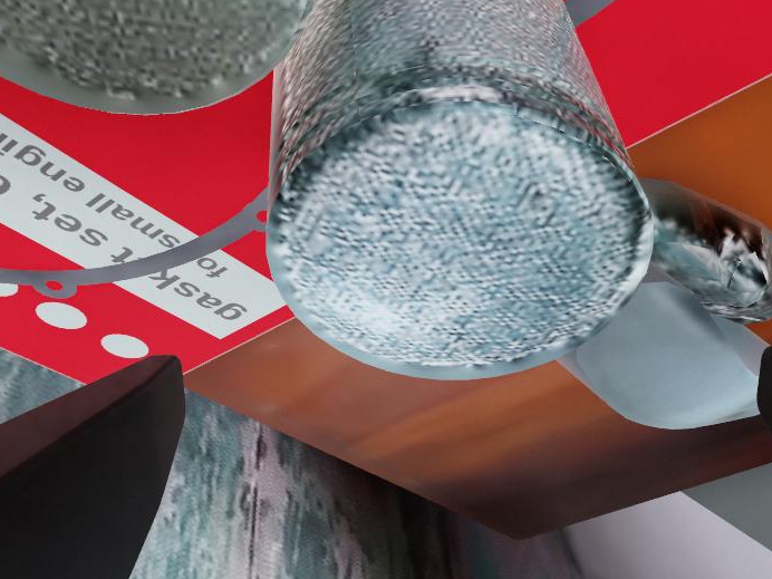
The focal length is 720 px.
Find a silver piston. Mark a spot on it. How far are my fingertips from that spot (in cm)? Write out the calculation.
Where the fingertips would meet: pixel (469, 384), depth ≈ 10.8 cm
Silver piston: pixel (447, 155), depth ≈ 10.2 cm
Ahead = object depth - fingertip depth = 10.2 - 10.8 = -0.6 cm
Right of the fingertips ≈ -0.4 cm
Down from the fingertips ≈ -3.4 cm
Straight-line distance = √(ahead² + right² + down²) = √((-0.6)² + (-0.4)² + (-3.4)²) = 3.5 cm
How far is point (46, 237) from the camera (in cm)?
20.0
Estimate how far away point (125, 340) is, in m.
0.24
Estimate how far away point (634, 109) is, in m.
0.17
